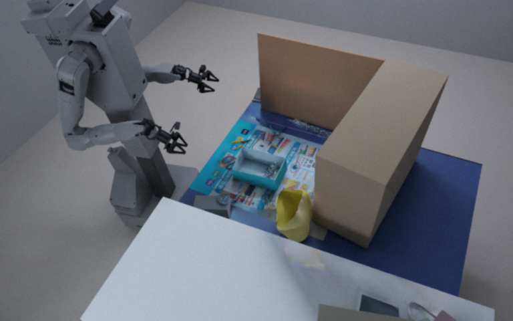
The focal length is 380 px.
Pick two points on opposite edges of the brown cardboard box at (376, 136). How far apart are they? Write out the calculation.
True size ≈ 89.6 cm
Edges: (326, 228), (416, 65)
Apparent size = sqrt((416 - 326)^2 + (228 - 65)^2) = 186 px
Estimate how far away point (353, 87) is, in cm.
207.6
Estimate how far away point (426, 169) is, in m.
2.113
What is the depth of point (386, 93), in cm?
172.9
